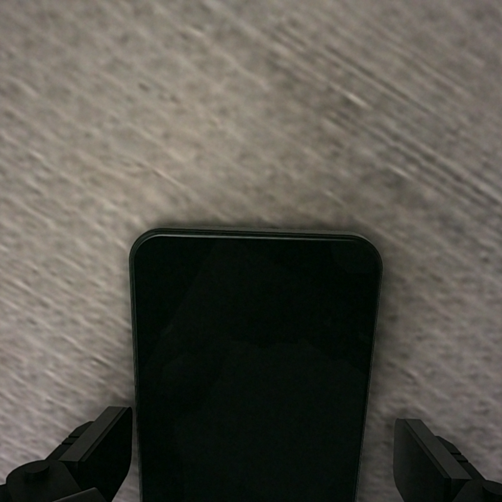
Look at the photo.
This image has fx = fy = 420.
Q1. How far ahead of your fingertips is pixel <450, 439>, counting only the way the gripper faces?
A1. 6 millimeters

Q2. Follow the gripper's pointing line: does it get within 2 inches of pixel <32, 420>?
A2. nope

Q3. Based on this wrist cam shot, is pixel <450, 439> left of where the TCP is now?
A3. nope

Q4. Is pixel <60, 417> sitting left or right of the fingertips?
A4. left

